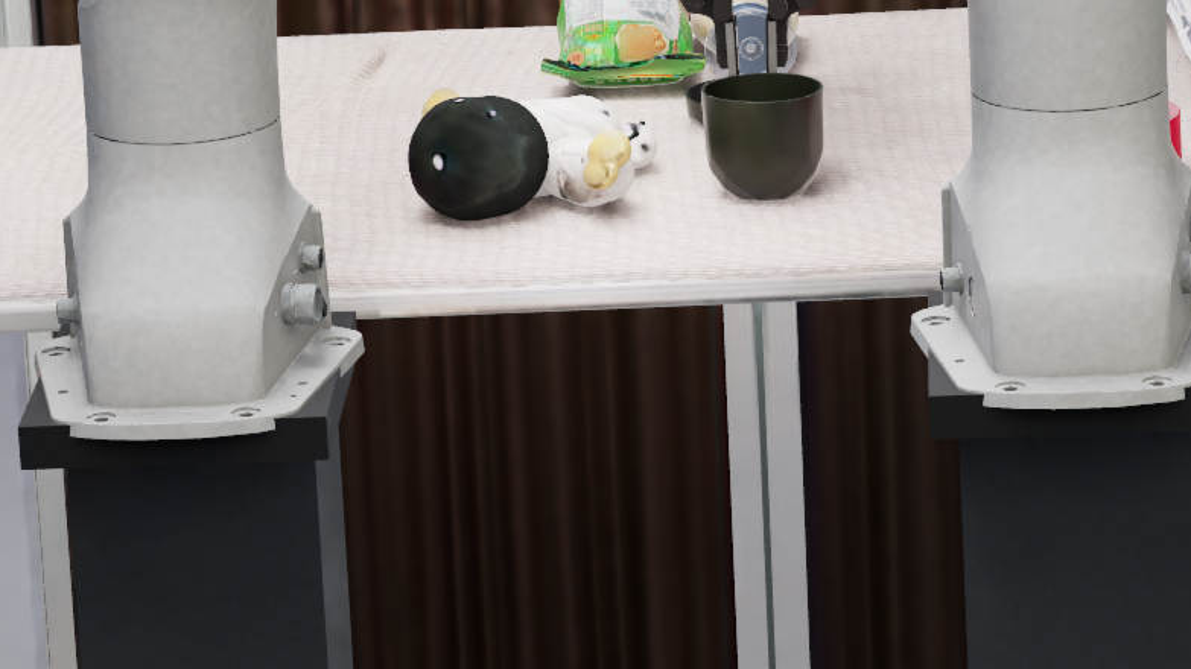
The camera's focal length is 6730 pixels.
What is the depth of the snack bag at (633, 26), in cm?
457.0
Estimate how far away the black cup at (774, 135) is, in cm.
415.0
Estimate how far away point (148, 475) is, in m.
3.778
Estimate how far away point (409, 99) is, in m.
4.441
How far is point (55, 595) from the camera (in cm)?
499.2
